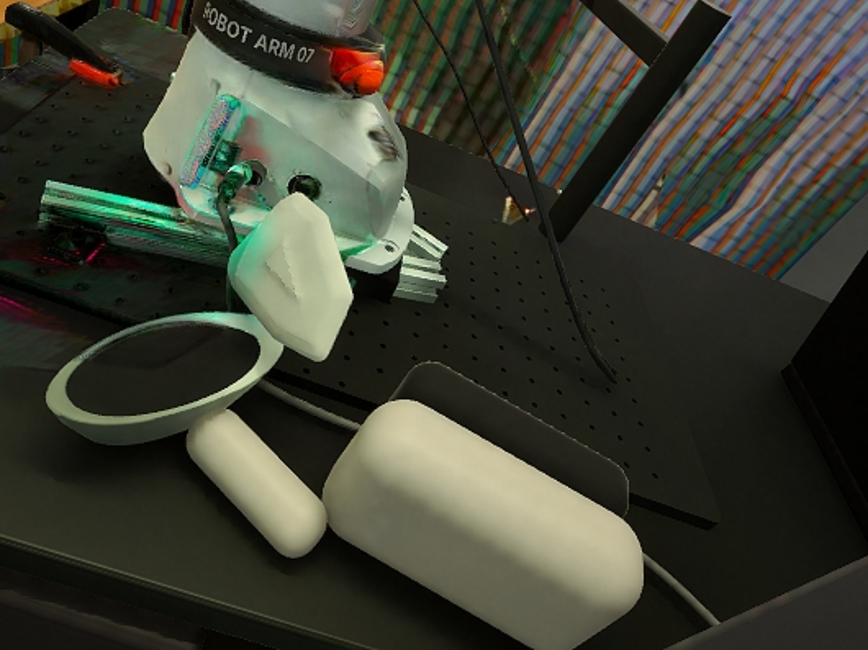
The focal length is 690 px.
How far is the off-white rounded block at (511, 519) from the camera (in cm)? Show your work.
True span ≈ 15.8 cm
Endpoints: (358, 431), (640, 594)
Apparent span = √((640 − 358)² + (594 − 431)²) = 326 px
Depth = focal length × true span / apparent span = 690 × 15.8 / 326 = 33.4 cm
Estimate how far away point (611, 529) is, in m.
0.35
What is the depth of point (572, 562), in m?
0.33
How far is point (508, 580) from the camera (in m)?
0.34
